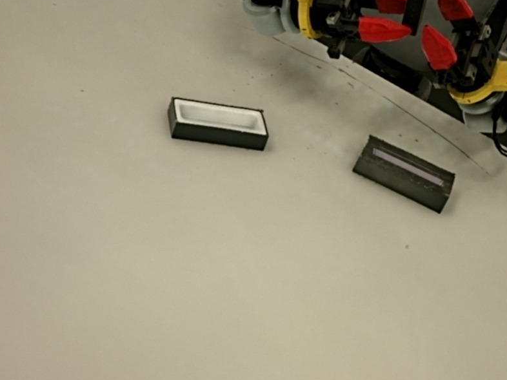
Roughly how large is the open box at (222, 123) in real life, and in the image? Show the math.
Actual size ≈ 11.1 cm
Edges: (167, 116), (267, 130)
Apparent size = √((267 - 167)² + (130 - 116)²) = 101 px
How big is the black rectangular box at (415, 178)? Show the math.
Actual size ≈ 11.2 cm
Edges: (361, 151), (449, 195)
Apparent size = √((449 - 361)² + (195 - 151)²) = 98 px
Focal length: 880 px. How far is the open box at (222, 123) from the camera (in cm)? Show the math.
Depth = focal length × actual size / apparent size = 880 × 11.1 / 101 = 96.7 cm
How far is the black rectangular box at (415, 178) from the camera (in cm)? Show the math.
Depth = focal length × actual size / apparent size = 880 × 11.2 / 98 = 100.6 cm
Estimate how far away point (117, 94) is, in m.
0.981
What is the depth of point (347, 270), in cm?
88.0
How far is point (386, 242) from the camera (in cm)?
93.8
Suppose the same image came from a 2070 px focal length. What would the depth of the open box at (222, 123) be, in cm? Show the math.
Depth = focal length × actual size / apparent size = 2070 × 11.1 / 101 = 227.5 cm
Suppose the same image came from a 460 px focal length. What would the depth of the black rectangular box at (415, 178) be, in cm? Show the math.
Depth = focal length × actual size / apparent size = 460 × 11.2 / 98 = 52.6 cm
